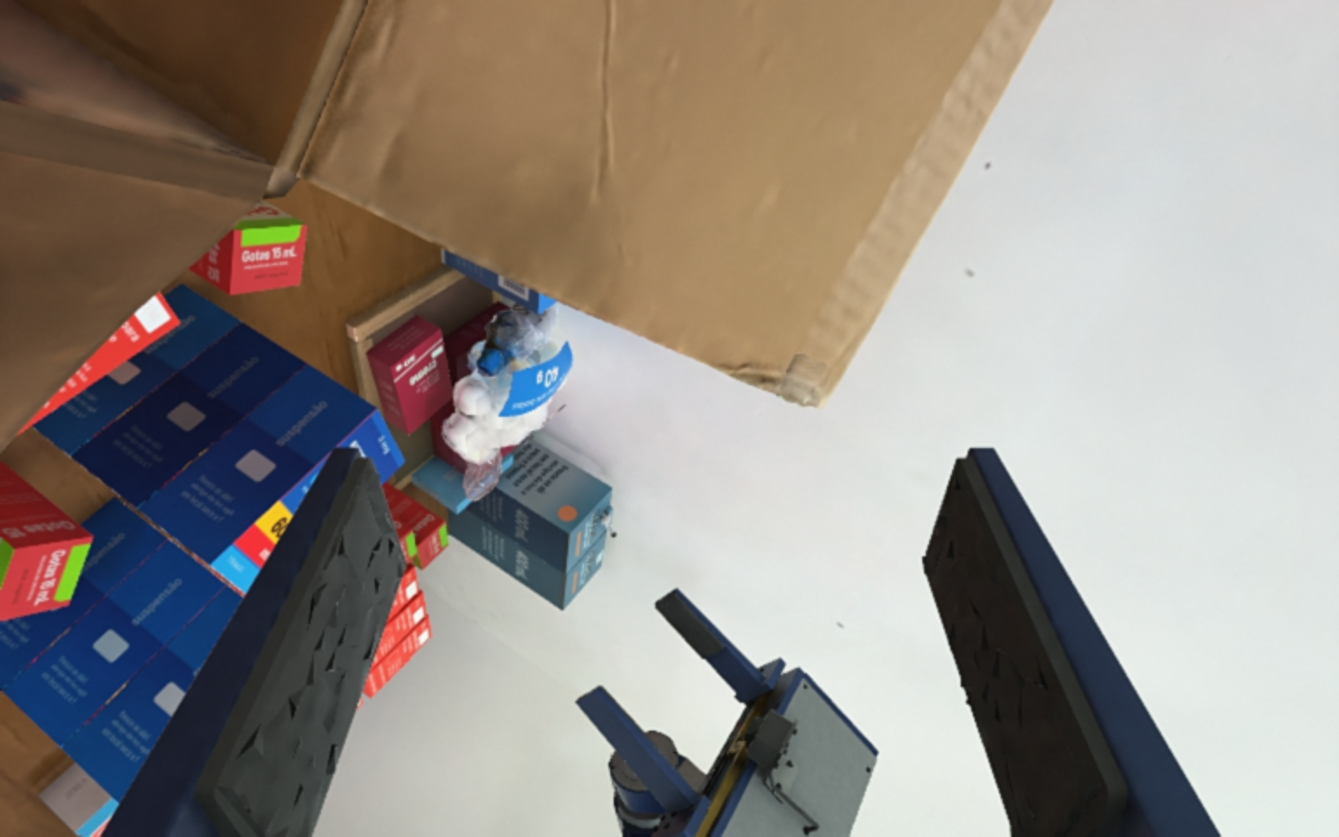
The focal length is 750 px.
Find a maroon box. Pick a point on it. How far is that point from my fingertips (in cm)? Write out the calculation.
Where the fingertips would meet: pixel (664, 513), depth ≈ 12.1 cm
Maroon box: pixel (424, 382), depth ≈ 61.4 cm
Forward = object depth - fingertip depth = 61.4 - 12.1 = 49.3 cm
Right of the fingertips ≈ -19.9 cm
Down from the fingertips ≈ -4.4 cm
Total distance = sqrt(forward^2 + right^2 + down^2) = sqrt(49.3^2 + (-19.9)^2 + (-4.4)^2) = 53.3 cm
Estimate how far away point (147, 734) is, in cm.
38.6
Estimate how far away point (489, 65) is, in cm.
13.2
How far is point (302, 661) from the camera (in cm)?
9.1
